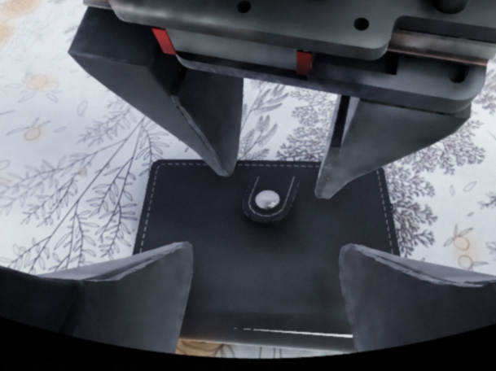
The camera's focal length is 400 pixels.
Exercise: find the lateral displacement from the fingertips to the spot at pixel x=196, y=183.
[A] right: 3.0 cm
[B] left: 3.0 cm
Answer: [B] left: 3.0 cm
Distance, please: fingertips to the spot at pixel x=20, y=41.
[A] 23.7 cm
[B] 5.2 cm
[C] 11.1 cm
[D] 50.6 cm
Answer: [A] 23.7 cm
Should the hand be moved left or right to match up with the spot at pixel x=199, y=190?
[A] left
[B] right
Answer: [A] left
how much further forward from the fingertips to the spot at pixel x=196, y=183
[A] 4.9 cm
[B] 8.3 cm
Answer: [A] 4.9 cm
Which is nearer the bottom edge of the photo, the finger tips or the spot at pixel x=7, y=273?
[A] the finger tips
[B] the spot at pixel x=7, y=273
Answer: [B] the spot at pixel x=7, y=273
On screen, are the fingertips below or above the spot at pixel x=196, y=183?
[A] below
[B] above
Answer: [A] below
